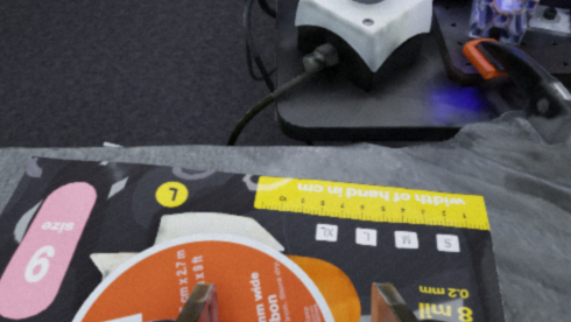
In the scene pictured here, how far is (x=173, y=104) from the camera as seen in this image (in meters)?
1.405

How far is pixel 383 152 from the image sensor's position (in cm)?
34.0

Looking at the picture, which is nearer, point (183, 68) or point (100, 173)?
point (100, 173)

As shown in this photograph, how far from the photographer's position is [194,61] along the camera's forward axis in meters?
1.531

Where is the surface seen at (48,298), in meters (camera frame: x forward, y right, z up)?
(0.208, -0.104, -0.060)

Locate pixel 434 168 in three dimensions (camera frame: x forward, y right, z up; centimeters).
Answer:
(33.0, 10.2, -0.5)

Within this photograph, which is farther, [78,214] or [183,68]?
[183,68]

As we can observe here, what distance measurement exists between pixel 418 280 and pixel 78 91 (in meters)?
1.423

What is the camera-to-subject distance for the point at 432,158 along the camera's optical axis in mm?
336

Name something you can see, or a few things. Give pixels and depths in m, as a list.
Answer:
- emergency stop box (346,18): 0.344 m

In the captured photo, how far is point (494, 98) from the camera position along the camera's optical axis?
37.3 cm

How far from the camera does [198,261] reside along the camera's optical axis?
0.603 ft

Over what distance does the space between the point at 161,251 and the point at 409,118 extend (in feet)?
0.762

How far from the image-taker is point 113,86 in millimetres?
1451

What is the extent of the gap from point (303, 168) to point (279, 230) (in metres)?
0.106

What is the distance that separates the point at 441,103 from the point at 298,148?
0.389ft

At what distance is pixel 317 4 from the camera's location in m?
0.357

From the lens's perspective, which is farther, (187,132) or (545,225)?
(187,132)
